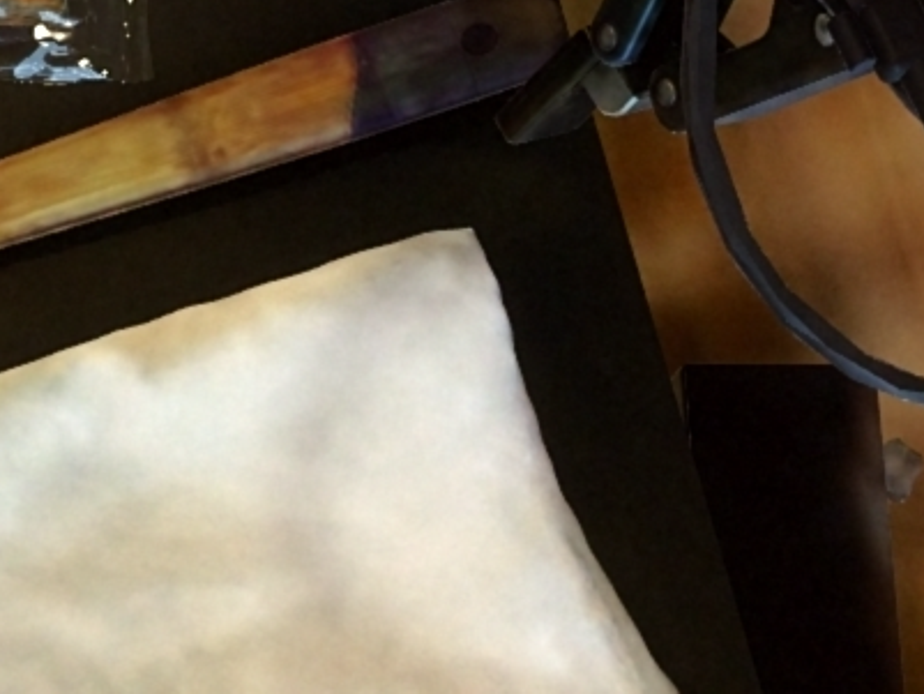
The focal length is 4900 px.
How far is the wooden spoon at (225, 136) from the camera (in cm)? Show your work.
True size ≈ 2.2 cm
Edges: (208, 83), (239, 177)
Size in pixels = sqrt((239 - 208)^2 + (177 - 83)^2) = 99 px
Distance = focal length * true size / size in pixels = 4900 * 2.2 / 99 = 108.9 cm
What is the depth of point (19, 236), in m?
1.050
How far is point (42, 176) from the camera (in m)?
1.054
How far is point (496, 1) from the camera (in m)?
1.092
